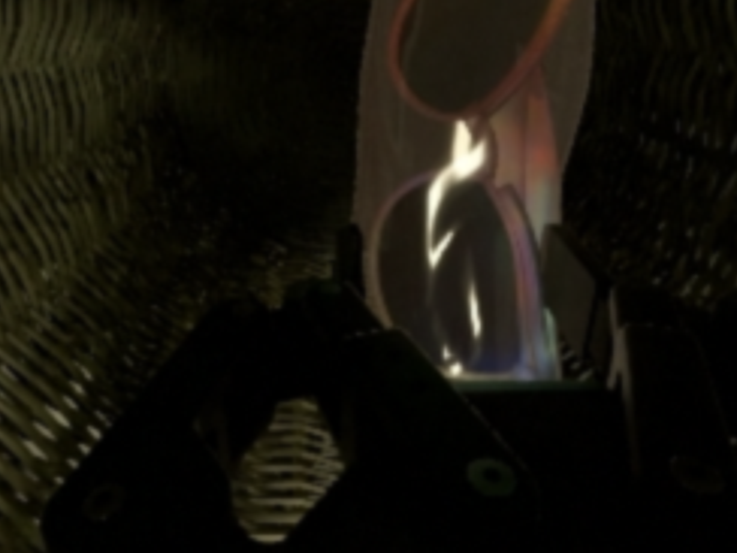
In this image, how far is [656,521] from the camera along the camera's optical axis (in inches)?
2.92

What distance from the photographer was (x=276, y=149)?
10.90 inches

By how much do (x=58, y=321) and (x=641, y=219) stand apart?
0.206m

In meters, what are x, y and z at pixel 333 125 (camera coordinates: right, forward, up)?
(-0.018, 0.273, 0.077)

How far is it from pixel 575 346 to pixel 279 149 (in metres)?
0.182

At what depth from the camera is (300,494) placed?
0.201 metres

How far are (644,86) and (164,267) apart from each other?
0.655 ft

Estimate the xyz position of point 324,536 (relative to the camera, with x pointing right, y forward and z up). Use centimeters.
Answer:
(-0.6, 7.4, -3.2)

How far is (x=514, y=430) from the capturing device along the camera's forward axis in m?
0.090

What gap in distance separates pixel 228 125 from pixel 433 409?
22.2cm

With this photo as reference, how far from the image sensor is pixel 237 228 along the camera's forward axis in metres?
0.291

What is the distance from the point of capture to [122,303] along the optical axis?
7.81 inches

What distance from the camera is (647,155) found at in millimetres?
211

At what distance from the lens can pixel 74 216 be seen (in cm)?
18.8

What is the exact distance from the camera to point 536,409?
9.5 cm

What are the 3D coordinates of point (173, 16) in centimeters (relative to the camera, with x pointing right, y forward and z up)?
(-9.0, 24.1, 11.9)
